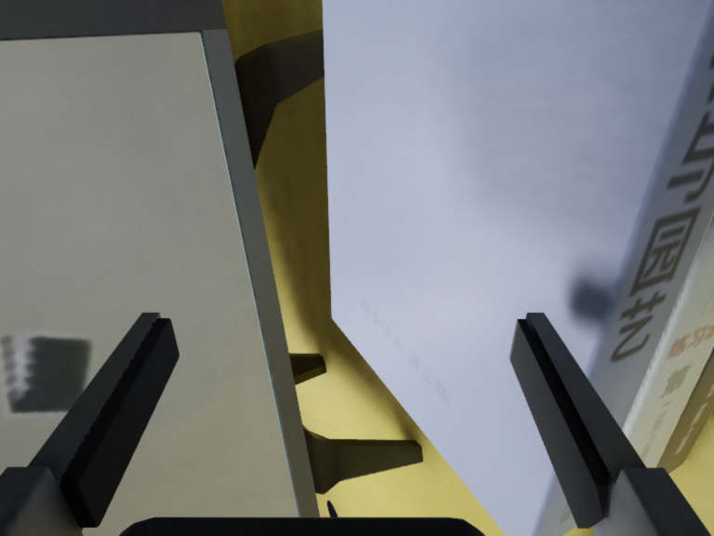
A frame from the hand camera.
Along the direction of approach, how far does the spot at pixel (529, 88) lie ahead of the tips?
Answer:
approx. 0.034 metres
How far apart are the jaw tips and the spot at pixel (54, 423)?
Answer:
approx. 0.250 metres
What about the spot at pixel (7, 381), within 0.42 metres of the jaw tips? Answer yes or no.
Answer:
yes
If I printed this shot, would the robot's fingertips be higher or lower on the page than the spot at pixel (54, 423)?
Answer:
higher
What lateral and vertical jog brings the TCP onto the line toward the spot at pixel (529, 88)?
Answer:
0.047 metres to the right, 0.052 metres up
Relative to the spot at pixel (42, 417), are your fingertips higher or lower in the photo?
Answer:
higher
